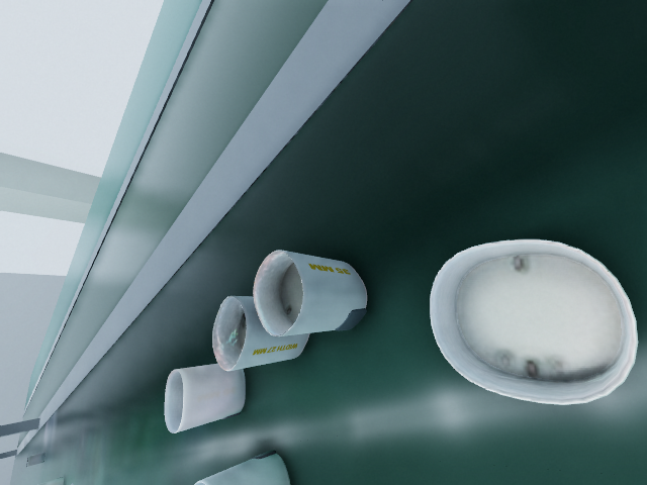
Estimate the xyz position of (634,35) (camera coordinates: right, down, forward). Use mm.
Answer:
(78, -52, 70)

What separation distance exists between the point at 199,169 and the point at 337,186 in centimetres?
20.1

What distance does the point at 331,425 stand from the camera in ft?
0.386

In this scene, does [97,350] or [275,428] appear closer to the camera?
[275,428]

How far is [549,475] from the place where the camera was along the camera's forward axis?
0.227 ft

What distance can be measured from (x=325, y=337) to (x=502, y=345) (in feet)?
0.263

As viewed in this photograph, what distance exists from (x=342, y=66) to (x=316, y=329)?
0.132 metres

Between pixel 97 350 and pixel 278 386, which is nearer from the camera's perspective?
pixel 278 386

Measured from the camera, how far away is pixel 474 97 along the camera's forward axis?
0.316 feet

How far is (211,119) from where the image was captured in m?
0.280

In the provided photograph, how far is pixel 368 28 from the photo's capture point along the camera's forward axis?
0.450 ft

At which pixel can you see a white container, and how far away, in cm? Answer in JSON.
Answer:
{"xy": [574, 348], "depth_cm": 5.2}

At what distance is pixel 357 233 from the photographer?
0.124 metres

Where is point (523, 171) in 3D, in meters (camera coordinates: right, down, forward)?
(0.059, -0.021, 0.083)

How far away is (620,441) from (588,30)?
4.06 inches

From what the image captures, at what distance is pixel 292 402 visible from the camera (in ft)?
0.446

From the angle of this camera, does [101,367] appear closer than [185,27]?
No

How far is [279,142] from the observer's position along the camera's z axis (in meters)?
0.178
